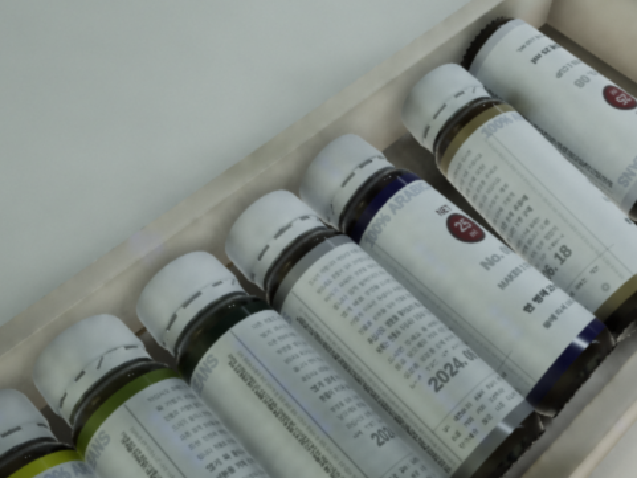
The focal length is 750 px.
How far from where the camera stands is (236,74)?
0.734 feet

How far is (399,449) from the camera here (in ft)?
0.471

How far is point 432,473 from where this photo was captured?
0.144 metres

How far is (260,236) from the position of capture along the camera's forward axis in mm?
166

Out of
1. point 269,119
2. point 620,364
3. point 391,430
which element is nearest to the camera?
point 391,430

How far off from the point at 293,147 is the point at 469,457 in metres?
0.078

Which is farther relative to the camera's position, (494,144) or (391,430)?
(494,144)

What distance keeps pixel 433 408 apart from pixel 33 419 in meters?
0.079

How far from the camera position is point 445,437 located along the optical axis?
14.3cm

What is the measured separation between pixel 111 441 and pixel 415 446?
58mm

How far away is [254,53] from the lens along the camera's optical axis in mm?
228

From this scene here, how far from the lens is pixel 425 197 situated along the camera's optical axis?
16.9 centimetres

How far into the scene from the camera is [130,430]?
0.470 feet

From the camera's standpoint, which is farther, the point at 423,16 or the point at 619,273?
the point at 423,16

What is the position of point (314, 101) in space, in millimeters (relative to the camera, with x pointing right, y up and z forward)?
(-1, 40, 218)

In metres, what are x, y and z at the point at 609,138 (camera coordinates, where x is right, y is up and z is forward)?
(0.070, 0.024, 0.178)

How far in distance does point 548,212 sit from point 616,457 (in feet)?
0.182
